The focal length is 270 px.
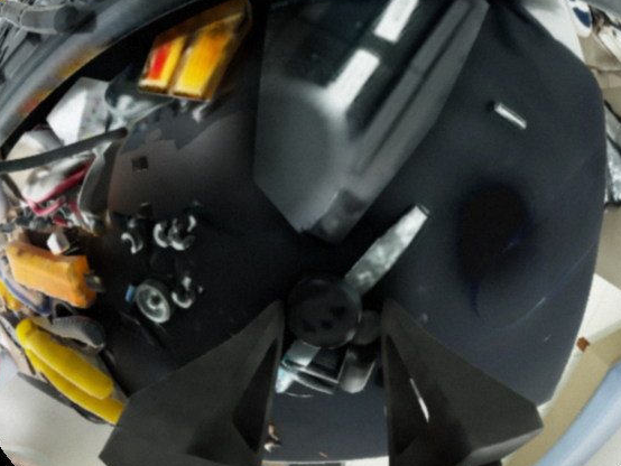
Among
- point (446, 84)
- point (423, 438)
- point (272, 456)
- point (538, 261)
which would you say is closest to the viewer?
point (423, 438)

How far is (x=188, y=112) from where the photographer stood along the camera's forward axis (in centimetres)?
9.5

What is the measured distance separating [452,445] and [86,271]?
0.156m

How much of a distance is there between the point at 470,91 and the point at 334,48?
0.055 metres

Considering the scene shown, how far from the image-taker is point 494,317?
11.1 cm

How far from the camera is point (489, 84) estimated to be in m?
0.080

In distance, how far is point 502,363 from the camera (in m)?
0.120

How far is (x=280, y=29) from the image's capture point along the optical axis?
0.243 ft

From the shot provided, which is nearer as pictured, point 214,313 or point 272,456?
point 214,313

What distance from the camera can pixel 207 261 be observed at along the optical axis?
0.114 metres

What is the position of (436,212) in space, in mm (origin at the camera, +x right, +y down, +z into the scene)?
(50, -8, 98)

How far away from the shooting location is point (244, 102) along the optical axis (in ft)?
0.303

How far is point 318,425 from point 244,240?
13.0 centimetres

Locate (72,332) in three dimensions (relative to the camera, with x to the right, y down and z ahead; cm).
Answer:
(-14.1, 6.1, 10.9)

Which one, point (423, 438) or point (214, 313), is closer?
point (423, 438)

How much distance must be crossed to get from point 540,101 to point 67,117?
0.680 ft

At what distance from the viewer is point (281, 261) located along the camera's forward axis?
110mm
